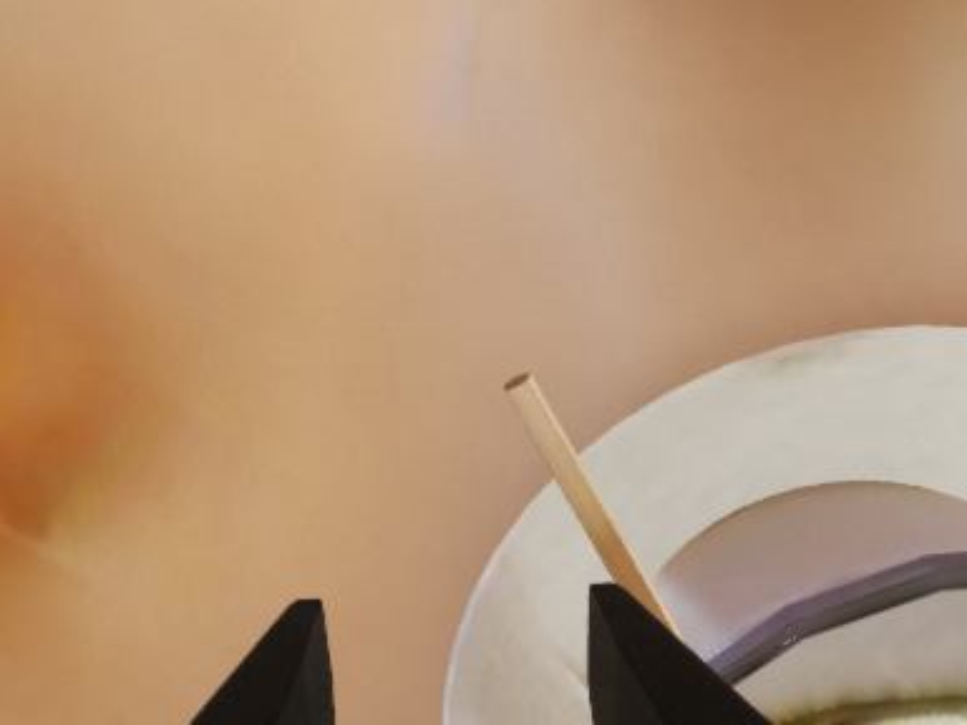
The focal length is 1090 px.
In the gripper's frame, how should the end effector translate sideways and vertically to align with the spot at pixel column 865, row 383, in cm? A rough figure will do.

right by 8, then down by 2

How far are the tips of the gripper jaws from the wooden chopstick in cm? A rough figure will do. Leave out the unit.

4

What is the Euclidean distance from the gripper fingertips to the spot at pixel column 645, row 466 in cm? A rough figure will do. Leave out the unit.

11

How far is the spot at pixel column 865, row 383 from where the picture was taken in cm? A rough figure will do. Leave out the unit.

20

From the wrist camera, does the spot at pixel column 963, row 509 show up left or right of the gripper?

right

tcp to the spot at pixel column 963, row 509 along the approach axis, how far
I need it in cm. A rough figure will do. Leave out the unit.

7

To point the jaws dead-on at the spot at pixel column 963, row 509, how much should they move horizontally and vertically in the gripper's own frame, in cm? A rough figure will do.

right by 9, then down by 3

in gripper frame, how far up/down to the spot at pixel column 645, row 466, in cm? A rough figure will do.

down by 4

